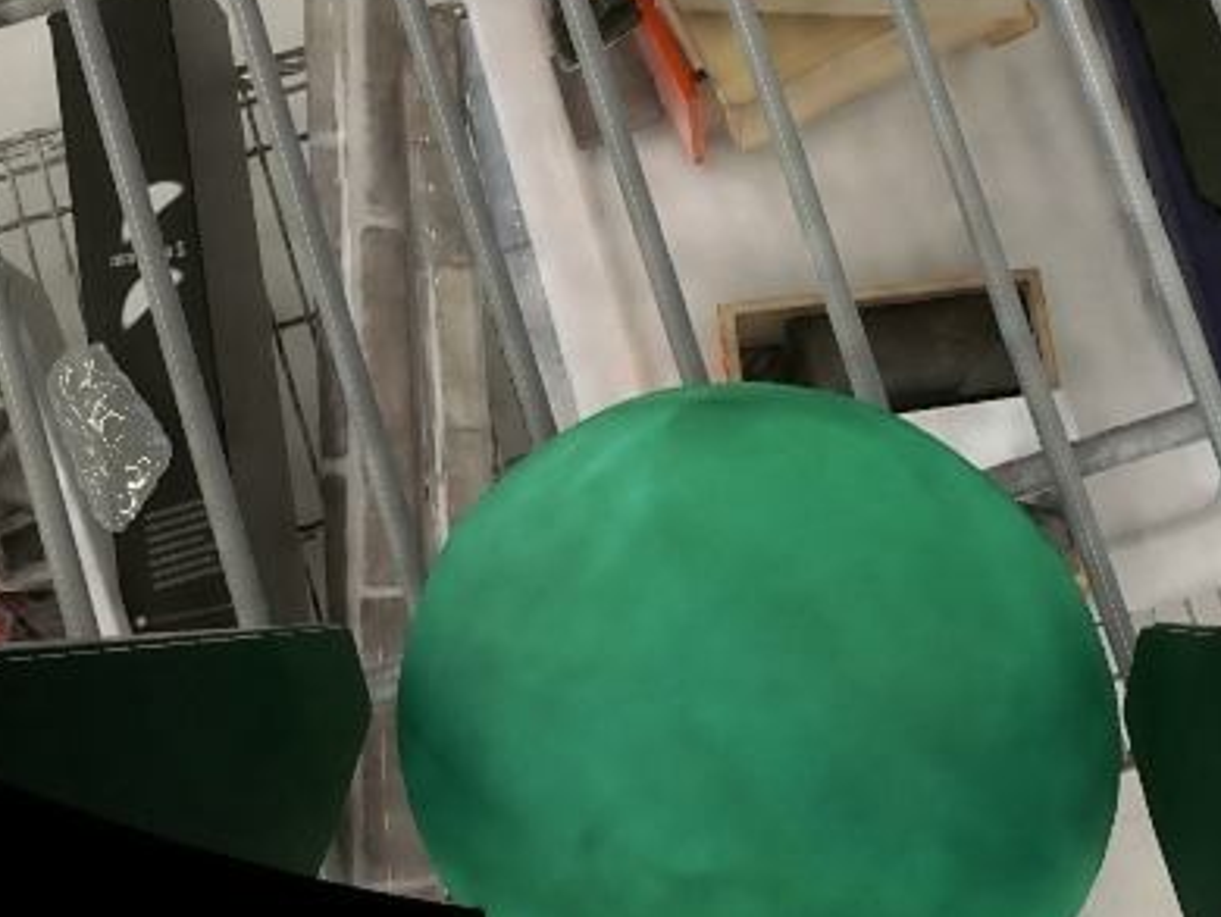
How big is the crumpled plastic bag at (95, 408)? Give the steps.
Physical size ≈ 8.0 cm
Edge pixels: (67, 350), (143, 503)
Size in pixels = √((143 - 67)² + (503 - 350)²) = 171 px
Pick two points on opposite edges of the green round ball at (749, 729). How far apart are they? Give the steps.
Physical size ≈ 6.2 cm
Edge pixels: (397, 729), (1120, 729)
Size in pixels = 1120 - 397 = 723 px
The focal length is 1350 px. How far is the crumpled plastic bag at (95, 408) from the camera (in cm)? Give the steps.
Depth = focal length × physical size / size in pixels = 1350 × 8.0 / 171 = 63.2 cm
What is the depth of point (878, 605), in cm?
10.7
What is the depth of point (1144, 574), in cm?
57.4
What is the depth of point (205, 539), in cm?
63.0
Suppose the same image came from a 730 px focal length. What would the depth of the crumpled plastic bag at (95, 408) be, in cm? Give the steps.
Depth = focal length × physical size / size in pixels = 730 × 8.0 / 171 = 34.2 cm
